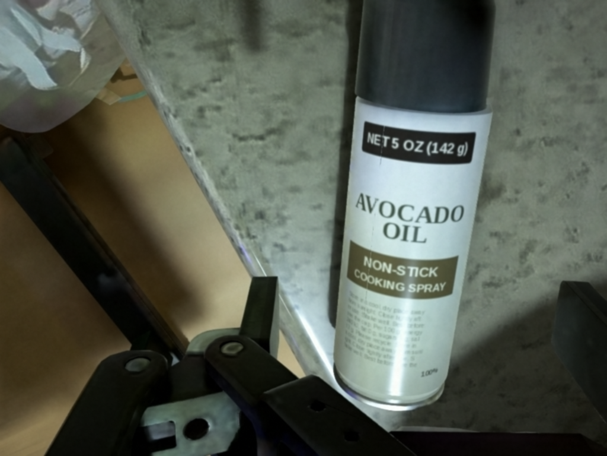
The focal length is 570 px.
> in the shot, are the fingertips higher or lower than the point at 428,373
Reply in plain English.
In the shot, the fingertips appear higher than the point at 428,373.
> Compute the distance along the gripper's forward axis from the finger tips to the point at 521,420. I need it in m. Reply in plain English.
Ignoring sideways offset, the point at 521,420 is ahead of the fingertips along the gripper's pointing direction by 0.101 m.
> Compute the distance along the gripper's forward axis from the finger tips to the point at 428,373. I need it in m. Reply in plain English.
Ignoring sideways offset, the point at 428,373 is ahead of the fingertips along the gripper's pointing direction by 0.043 m.
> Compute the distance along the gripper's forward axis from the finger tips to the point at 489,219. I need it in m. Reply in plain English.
Ignoring sideways offset, the point at 489,219 is ahead of the fingertips along the gripper's pointing direction by 0.094 m.
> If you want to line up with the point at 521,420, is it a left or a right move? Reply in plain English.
To bring the tool in line with the point at 521,420, nudge it right.
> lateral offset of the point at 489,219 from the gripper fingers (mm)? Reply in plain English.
Measured left/right from the fingertips, the point at 489,219 sits 52 mm to the right.
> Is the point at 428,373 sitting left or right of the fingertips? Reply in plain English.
Relative to the gripper, the point at 428,373 is on the right.
